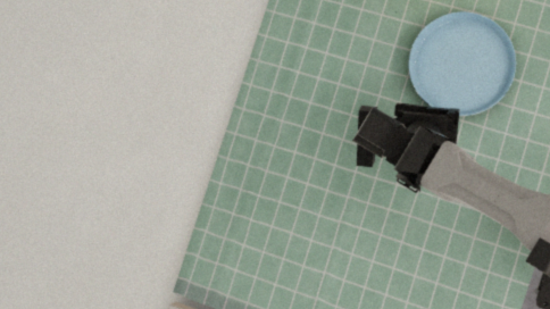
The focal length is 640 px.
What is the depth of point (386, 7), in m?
1.153
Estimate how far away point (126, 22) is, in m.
0.763
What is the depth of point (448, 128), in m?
0.973
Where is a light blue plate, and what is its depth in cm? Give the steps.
Position in the image: (447, 47)
Endpoints: (409, 64), (515, 64)
Span in pixels = 515 − 409 = 106 px
Actual span ≈ 18.3 cm
Distance from the camera = focal length × actual span / span in pixels = 640 × 18.3 / 106 = 110.5 cm
